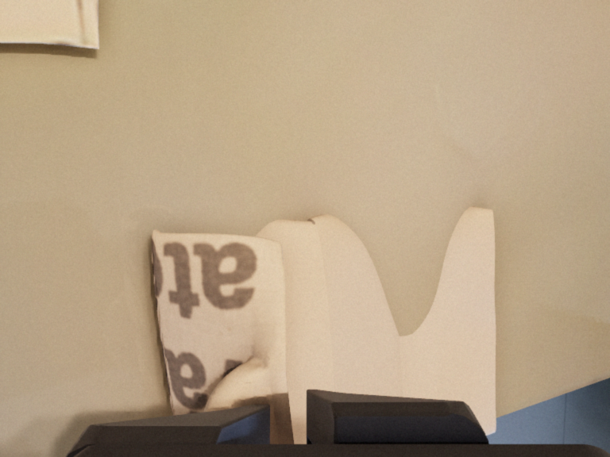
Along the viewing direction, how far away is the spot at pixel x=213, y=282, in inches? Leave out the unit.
6
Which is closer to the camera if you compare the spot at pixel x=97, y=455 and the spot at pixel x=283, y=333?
spot at pixel x=97, y=455
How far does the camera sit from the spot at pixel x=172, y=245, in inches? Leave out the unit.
6
